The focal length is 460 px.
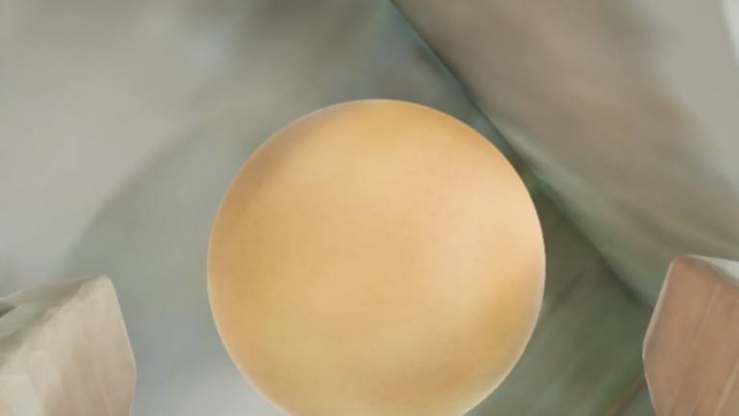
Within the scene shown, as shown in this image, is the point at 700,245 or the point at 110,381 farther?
the point at 700,245

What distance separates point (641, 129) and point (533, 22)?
3.2 cm

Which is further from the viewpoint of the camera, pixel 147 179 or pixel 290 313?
pixel 147 179

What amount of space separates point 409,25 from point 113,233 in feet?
0.33

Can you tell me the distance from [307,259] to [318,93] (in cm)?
6.7

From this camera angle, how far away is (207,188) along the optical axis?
0.13m

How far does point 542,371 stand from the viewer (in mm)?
251

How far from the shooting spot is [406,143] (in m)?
0.08

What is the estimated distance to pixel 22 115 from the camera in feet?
0.33

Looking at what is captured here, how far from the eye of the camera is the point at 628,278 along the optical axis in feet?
0.78

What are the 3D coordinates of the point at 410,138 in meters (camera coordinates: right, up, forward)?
(0.008, 0.013, 0.085)

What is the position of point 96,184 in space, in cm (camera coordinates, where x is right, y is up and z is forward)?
(-6.7, 0.6, 11.3)

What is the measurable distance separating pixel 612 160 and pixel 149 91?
116mm

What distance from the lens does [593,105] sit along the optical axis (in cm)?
9.8

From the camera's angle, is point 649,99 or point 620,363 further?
point 620,363

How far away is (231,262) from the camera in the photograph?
85 mm

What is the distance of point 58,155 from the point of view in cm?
10.7
